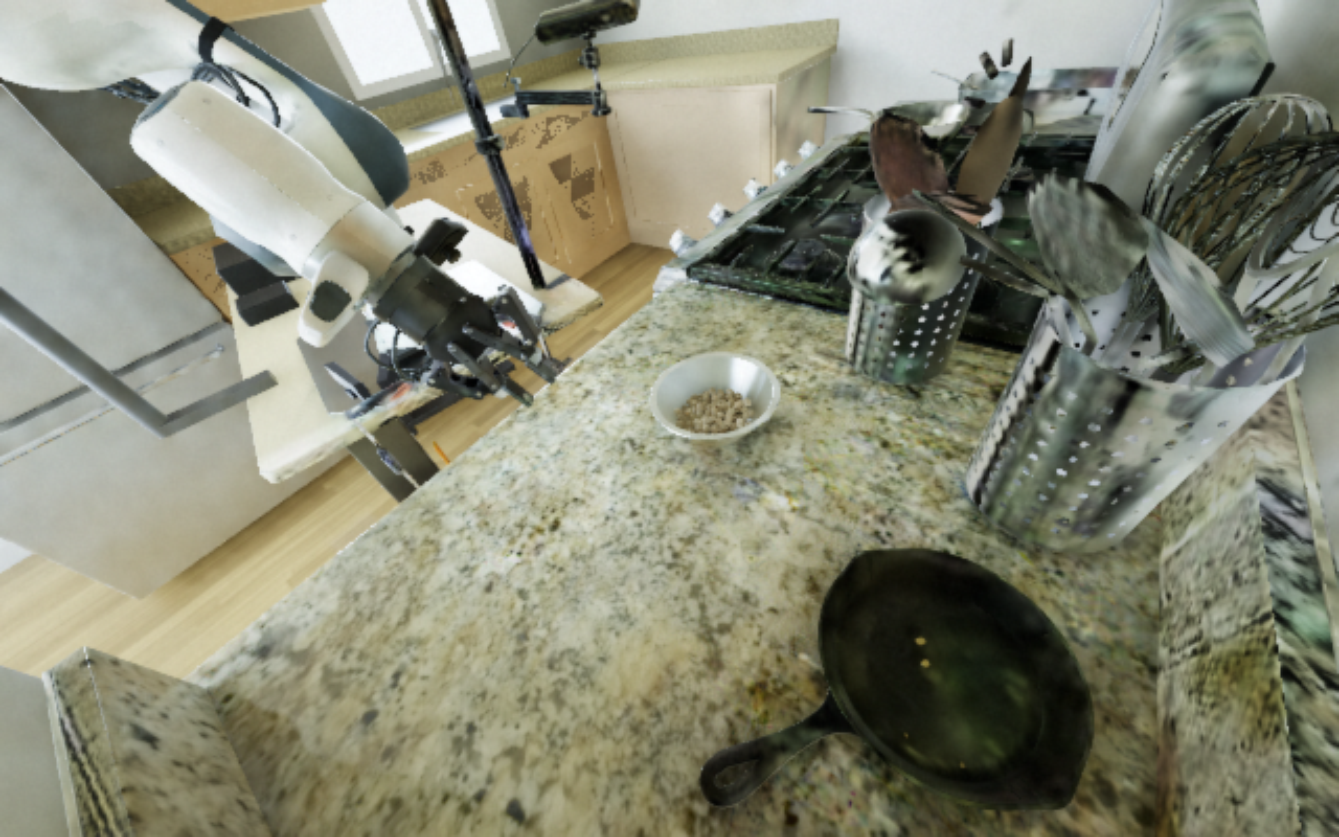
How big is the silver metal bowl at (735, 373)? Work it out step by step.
Actual span ≈ 13.8 cm
Edges: (651, 398), (780, 398)
Span in pixels = 780 - 651 = 129 px
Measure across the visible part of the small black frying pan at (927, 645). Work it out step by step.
Actual span ≈ 14.7 cm
Edges: (896, 771), (899, 548)
Span in pixels = √((899 - 896)² + (771 - 548)²) = 223 px
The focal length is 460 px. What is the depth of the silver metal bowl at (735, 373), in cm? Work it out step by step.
Distance from the camera = focal length × actual span / span in pixels = 460 × 13.8 / 129 = 49.2 cm
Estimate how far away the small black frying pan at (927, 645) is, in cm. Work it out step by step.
Distance from the camera = focal length × actual span / span in pixels = 460 × 14.7 / 223 = 30.3 cm
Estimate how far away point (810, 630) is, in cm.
35.5
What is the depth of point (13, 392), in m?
1.185
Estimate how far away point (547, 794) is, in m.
0.306
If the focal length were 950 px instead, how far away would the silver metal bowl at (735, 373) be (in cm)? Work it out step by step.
Distance from the camera = focal length × actual span / span in pixels = 950 × 13.8 / 129 = 101.6 cm
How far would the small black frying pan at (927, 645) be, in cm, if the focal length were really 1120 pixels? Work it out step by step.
Distance from the camera = focal length × actual span / span in pixels = 1120 × 14.7 / 223 = 73.8 cm
